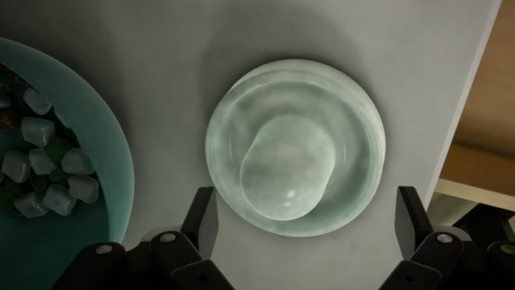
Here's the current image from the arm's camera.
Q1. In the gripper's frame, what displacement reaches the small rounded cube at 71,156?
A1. The hand-frame displacement from the fingertips to the small rounded cube at 71,156 is 144 millimetres left, 17 millimetres down and 83 millimetres forward.

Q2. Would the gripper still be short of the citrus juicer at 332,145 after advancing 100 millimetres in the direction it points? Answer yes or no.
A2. No

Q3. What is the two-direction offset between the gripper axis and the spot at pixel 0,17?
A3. The sideways and vertical offset from the gripper's axis to the spot at pixel 0,17 is 180 millimetres left and 64 millimetres up.

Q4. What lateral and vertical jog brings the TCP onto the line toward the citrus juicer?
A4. 14 millimetres right and 2 millimetres up, then it's aligned.

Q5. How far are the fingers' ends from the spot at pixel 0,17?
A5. I'd put it at 217 millimetres.

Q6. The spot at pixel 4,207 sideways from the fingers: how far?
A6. Probably 201 millimetres left.

